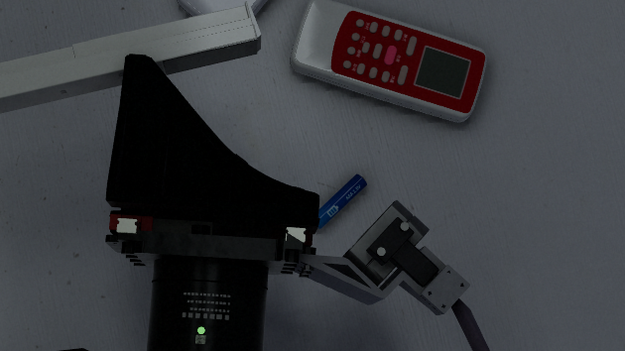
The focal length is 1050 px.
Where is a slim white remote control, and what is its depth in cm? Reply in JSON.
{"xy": [15, 91], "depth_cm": 51.9}
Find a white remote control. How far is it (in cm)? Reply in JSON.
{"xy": [350, 47], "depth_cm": 69.0}
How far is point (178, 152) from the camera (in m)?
0.514
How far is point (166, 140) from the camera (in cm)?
50.9
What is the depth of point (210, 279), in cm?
49.4
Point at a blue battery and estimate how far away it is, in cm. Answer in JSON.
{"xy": [344, 196], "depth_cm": 68.4}
